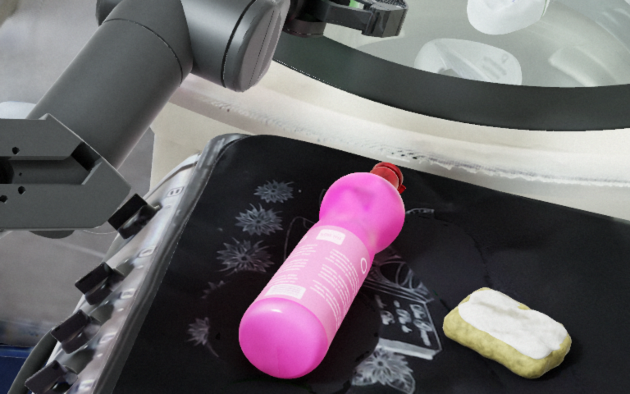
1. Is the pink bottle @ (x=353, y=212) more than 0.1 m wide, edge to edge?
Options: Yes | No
No
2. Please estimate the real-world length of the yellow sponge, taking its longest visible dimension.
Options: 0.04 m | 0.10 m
0.10 m
